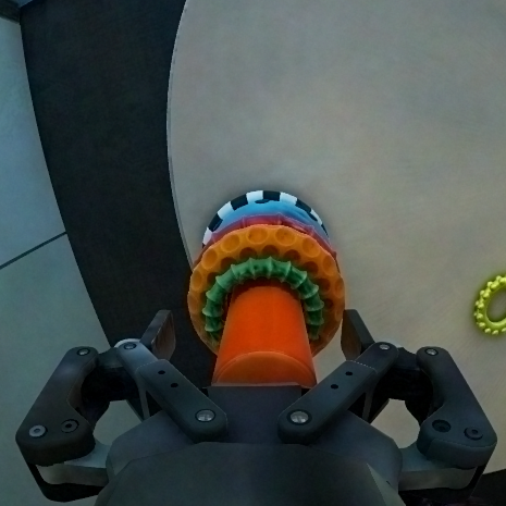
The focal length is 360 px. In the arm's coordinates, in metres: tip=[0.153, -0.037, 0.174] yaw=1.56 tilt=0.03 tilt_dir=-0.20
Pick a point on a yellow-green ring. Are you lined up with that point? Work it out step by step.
Yellow-green ring: at (495, 325)
Going straight down, the gripper lands at: (261, 259)
Error right in the picture ≈ 0.247 m
Error up in the picture ≈ -0.076 m
Picture right, in the arm's axes = (cos(yaw), sin(yaw)) = (cos(1.56), sin(1.56)) = (0.011, 1.000)
Picture up, in the arm's axes = (-sin(yaw), cos(yaw)) = (-1.000, 0.011)
Move = error right × picture right + error up × picture up = 0.247 × (0.011, 1.000) + (-0.076) × (-1.000, 0.011) = (0.079, 0.246) m
Target = tip + move = (0.153, -0.037) + (0.079, 0.246) = (0.232, 0.209) m
Length of the move = √(0.079² + 0.246²) = 0.258 m
Lined up (within 0.02 m)? 0.258 ≥ 0.02, so no
